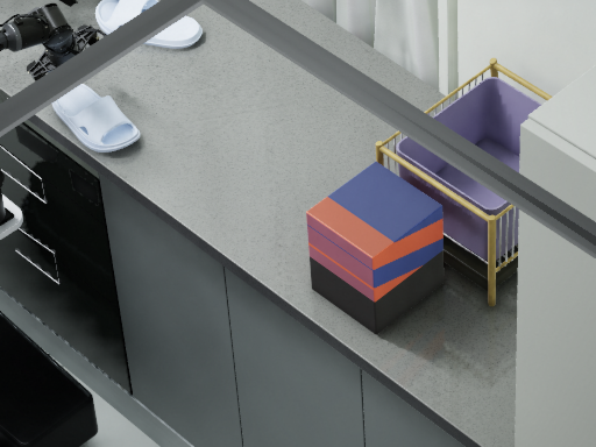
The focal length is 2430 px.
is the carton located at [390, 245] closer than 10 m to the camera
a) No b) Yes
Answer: b
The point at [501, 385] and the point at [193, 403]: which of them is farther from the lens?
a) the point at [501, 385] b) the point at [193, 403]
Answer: b
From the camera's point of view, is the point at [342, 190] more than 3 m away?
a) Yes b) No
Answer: a
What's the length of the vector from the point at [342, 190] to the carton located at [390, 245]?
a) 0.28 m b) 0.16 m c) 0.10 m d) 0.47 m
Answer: b
